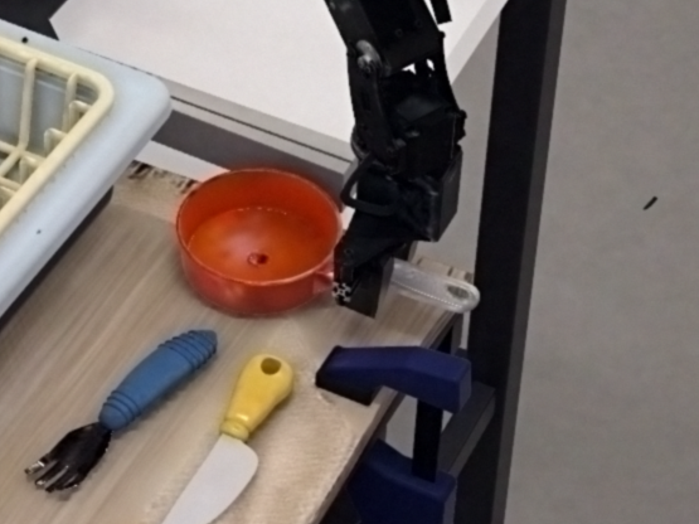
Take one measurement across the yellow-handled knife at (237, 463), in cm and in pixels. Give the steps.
Physical span ≈ 2.5 cm
Opposite edges: (211, 450), (254, 472)
Apparent span = sqrt((254 - 211)^2 + (472 - 450)^2) = 48 px
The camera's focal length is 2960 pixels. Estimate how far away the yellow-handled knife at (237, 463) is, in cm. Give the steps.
Distance = focal length * physical span / apparent span = 2960 * 2.5 / 48 = 154.2 cm
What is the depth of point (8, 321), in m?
1.561
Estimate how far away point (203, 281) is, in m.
1.580
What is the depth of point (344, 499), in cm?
195.7
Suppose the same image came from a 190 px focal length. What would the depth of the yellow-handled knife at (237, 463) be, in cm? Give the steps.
Distance = focal length * physical span / apparent span = 190 * 2.5 / 48 = 9.9 cm
